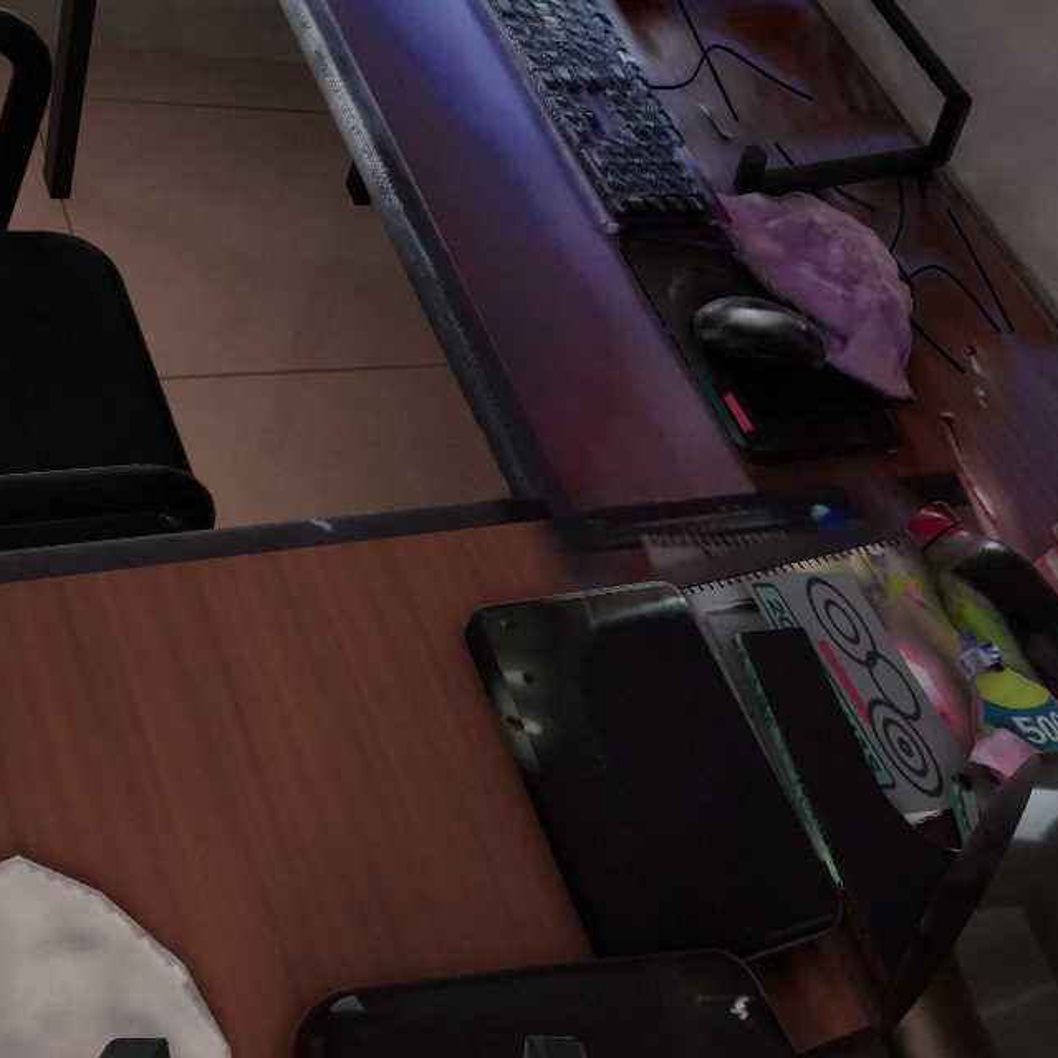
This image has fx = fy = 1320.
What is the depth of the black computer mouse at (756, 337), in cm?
106.0
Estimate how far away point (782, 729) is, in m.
0.83
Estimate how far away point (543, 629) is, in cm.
81.9
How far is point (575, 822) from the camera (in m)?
0.76
